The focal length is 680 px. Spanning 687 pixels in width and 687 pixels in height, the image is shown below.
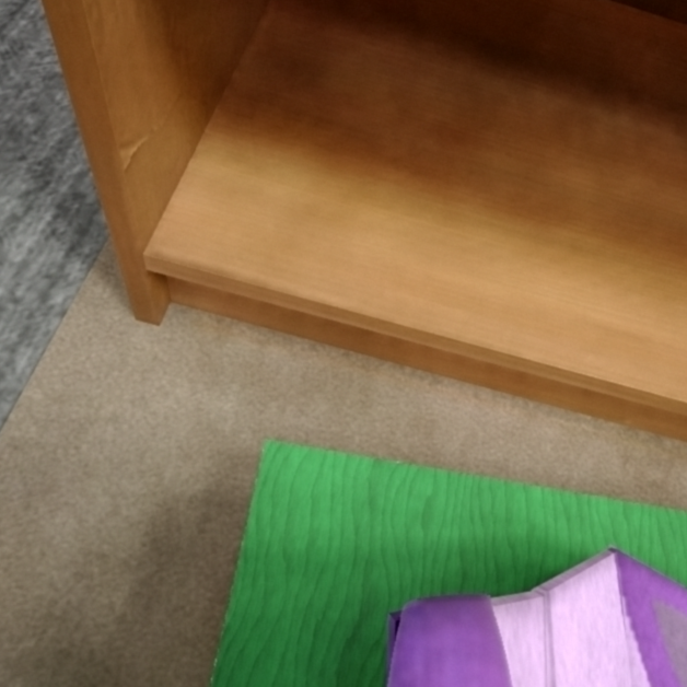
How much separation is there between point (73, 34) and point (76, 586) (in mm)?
226

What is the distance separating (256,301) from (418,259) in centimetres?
8.8

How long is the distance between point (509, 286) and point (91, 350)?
21.4cm

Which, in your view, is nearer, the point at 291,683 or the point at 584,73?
the point at 291,683

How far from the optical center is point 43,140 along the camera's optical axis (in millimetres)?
436

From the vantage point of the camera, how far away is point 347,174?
0.35 meters

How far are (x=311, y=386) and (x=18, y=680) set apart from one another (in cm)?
17.5

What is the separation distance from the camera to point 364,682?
0.744ft

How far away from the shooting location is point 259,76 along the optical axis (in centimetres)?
37.2

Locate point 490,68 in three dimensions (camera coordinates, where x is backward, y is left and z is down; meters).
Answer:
(-0.400, -0.090, -0.167)

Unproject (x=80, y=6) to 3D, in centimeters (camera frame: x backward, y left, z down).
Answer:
(-20.1, 7.5, -9.7)

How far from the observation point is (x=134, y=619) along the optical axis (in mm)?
311

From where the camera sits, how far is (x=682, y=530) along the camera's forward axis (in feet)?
0.86

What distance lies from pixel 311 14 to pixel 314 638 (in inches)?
13.29

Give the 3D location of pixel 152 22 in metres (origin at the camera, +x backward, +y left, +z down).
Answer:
(-0.249, 0.068, -0.116)

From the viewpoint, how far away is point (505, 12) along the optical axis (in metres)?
0.43

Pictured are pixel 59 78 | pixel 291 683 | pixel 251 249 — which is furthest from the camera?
pixel 59 78

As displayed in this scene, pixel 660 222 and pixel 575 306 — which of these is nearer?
pixel 575 306

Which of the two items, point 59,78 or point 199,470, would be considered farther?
point 59,78

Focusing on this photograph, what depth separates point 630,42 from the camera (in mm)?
431

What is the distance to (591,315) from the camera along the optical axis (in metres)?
0.33

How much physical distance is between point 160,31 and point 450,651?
10.02 inches

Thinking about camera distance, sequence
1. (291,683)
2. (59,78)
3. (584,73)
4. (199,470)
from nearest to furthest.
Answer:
(291,683), (199,470), (584,73), (59,78)
